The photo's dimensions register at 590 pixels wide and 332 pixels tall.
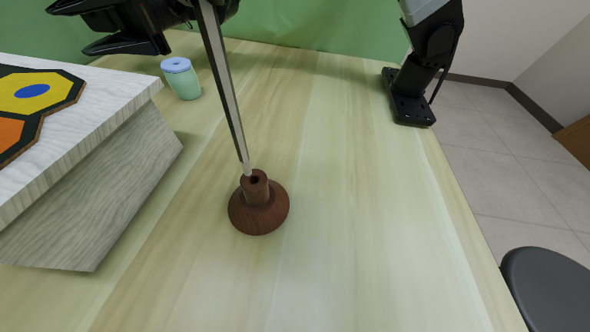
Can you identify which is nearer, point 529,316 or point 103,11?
point 103,11

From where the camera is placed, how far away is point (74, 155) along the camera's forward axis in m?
0.122

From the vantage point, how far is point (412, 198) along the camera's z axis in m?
0.234

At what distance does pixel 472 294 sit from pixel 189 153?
373mm

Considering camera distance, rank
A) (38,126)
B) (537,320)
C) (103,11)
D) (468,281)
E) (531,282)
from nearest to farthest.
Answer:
(38,126) < (468,281) < (103,11) < (537,320) < (531,282)

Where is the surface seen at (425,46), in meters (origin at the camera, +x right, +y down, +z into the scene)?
(0.207, -0.189, 0.271)

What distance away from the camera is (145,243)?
0.178 meters

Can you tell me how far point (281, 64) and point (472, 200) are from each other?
1.453m

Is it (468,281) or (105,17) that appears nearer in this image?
(468,281)

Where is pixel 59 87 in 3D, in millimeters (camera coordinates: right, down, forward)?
(-209, -69, 152)

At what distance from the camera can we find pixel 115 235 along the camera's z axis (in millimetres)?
175

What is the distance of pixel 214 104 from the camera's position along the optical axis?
1.045 feet

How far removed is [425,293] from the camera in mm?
171

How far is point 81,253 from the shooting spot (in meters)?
0.147

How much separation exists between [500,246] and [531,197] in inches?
21.90

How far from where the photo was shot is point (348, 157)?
0.876ft

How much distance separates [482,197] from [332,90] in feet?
4.704

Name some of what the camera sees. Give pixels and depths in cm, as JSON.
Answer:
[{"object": "green container", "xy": [185, 87], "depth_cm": 29.6}]
